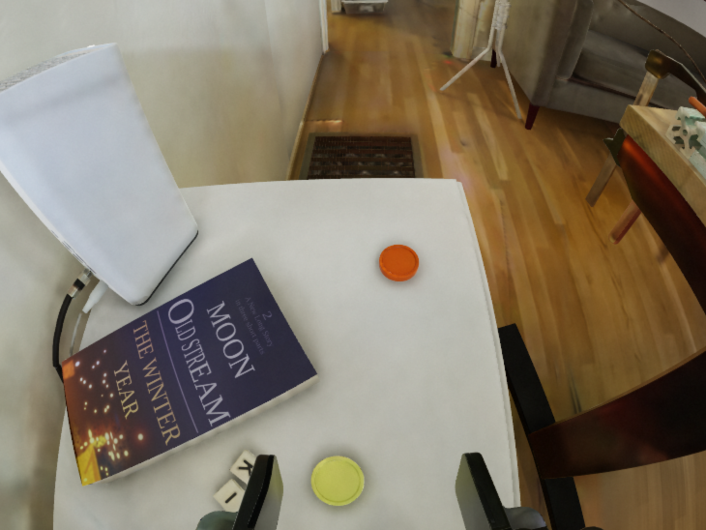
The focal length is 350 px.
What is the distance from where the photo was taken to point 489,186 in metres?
1.199

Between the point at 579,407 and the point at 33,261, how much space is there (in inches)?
43.74

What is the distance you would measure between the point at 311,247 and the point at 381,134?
121.1 cm

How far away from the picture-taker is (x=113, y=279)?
22.4 centimetres

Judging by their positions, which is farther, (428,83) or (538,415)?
(428,83)

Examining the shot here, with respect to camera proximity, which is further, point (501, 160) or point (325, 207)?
point (501, 160)

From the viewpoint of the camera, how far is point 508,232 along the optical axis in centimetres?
107.6

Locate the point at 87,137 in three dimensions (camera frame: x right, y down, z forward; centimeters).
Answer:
(-16.3, -7.7, 16.0)

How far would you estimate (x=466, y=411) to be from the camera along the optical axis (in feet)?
0.705

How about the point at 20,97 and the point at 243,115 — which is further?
the point at 243,115

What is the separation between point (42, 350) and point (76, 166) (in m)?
0.201

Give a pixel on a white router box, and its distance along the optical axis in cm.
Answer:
[91,129], 16.0 cm

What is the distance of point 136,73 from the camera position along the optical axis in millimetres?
342

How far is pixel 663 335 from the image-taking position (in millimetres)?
825

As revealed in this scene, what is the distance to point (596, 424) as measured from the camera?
413 millimetres

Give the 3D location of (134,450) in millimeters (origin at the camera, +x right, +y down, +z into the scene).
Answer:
(-143, 121, 174)

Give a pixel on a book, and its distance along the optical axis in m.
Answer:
[131, 383], 0.200 m

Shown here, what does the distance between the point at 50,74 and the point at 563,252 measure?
1.259m

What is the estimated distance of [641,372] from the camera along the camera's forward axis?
0.770 meters
